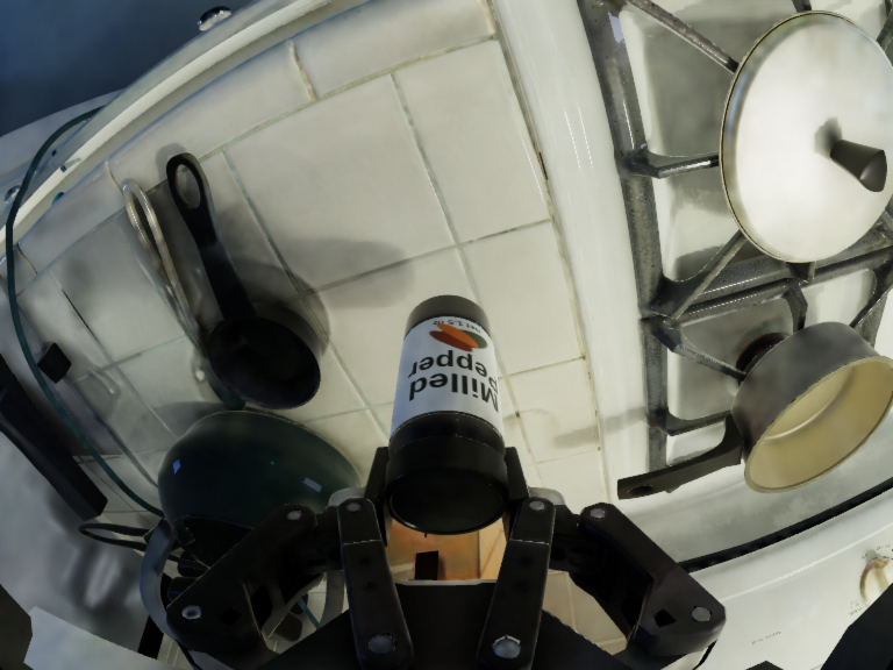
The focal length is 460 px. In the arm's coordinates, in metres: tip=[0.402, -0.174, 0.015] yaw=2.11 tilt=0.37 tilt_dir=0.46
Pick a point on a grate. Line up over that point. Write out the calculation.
Grate: pixel (663, 329)
Going straight down, the gripper lands at: (450, 347)
Offset right in the image ≈ 0.151 m
Offset up in the image ≈ -0.026 m (as if seen from straight overhead; perspective puts the point's pixel above the landing spot)
Image right, in the arm's axes = (cos(yaw), sin(yaw)) = (cos(2.11), sin(2.11)) = (-0.513, 0.858)
Image up, in the arm's axes = (-sin(yaw), cos(yaw)) = (-0.858, -0.513)
Move = offset right × image right + offset up × image up = 0.151 × (-0.513, 0.858) + (-0.026) × (-0.858, -0.513) = (-0.055, 0.143) m
New position = tip + move = (0.402, -0.174) + (-0.055, 0.143) = (0.347, -0.031) m
Distance to move = √((-0.055)² + 0.143²) = 0.153 m
Lined up before the move (within 0.02 m)? 0.153 ≥ 0.02, so no
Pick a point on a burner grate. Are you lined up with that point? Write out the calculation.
Burner grate: pixel (607, 45)
Going straight down, the gripper lands at: (450, 347)
Offset right in the image ≈ 0.082 m
Offset up in the image ≈ 0.155 m
Image right, in the arm's axes = (cos(yaw), sin(yaw)) = (cos(2.11), sin(2.11)) = (-0.513, 0.858)
Image up, in the arm's axes = (-sin(yaw), cos(yaw)) = (-0.858, -0.513)
Move = offset right × image right + offset up × image up = 0.082 × (-0.513, 0.858) + 0.155 × (-0.858, -0.513) = (-0.175, -0.009) m
New position = tip + move = (0.402, -0.174) + (-0.175, -0.009) = (0.227, -0.183) m
Distance to move = √((-0.175)² + (-0.009)²) = 0.175 m
Lined up (within 0.02 m)? 0.175 ≥ 0.02, so no
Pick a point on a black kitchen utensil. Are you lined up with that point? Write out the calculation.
Black kitchen utensil: pixel (268, 353)
Going straight down, the gripper lands at: (450, 347)
Offset right in the image ≈ -0.139 m
Offset up in the image ≈ -0.055 m
Image right, in the arm's axes = (cos(yaw), sin(yaw)) = (cos(2.11), sin(2.11)) = (-0.513, 0.858)
Image up, in the arm's axes = (-sin(yaw), cos(yaw)) = (-0.858, -0.513)
Move = offset right × image right + offset up × image up = -0.139 × (-0.513, 0.858) + (-0.055) × (-0.858, -0.513) = (0.118, -0.091) m
New position = tip + move = (0.402, -0.174) + (0.118, -0.091) = (0.520, -0.265) m
Distance to move = √(0.118² + (-0.091)²) = 0.149 m
Lined up (within 0.02 m)? 0.149 ≥ 0.02, so no
